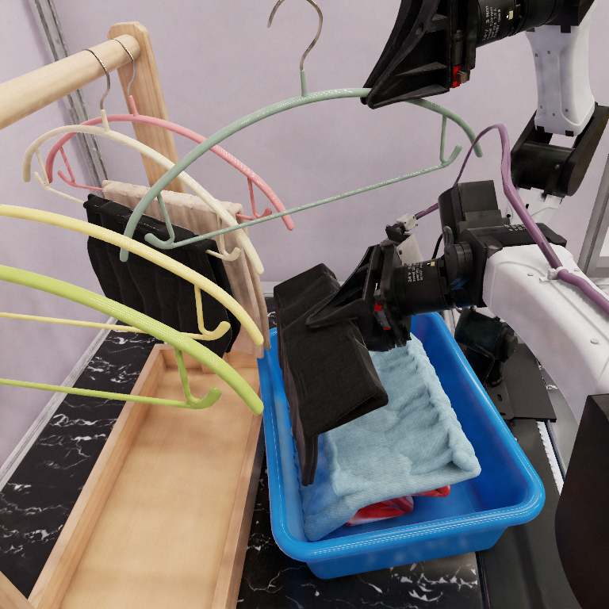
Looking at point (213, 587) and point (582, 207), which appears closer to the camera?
point (213, 587)

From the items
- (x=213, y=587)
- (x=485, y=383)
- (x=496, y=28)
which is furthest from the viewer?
(x=485, y=383)

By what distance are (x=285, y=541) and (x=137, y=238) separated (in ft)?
1.309

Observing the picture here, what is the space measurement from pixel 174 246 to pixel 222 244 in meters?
0.068

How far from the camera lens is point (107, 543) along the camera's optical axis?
677 mm

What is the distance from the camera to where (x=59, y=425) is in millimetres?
868

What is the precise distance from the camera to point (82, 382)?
952mm

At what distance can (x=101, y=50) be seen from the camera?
1.720 ft

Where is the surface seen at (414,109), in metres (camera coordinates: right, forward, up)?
(0.210, 0.943, 0.372)

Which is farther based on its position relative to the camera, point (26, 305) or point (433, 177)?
point (433, 177)

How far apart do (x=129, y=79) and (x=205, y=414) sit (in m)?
0.528

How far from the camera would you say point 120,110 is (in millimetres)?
1016

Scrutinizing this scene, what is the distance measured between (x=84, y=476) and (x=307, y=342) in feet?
1.558

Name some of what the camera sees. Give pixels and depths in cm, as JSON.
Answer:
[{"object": "cream hanger", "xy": [32, 147], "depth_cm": 65.7}, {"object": "black garment", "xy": [331, 370], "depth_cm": 49.7}, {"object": "lime green hanger", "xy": [246, 396], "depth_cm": 34.8}, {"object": "yellow hanger", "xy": [160, 262], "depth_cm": 40.2}, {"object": "pink hanger", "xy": [272, 199], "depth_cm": 58.4}, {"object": "pale green hanger", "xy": [139, 208], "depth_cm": 47.3}]

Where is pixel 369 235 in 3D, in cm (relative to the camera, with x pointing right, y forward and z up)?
(14.7, 111.2, 15.6)

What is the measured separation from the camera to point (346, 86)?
3.065 ft

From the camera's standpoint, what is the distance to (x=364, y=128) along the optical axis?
97.6 centimetres

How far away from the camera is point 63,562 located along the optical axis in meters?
0.621
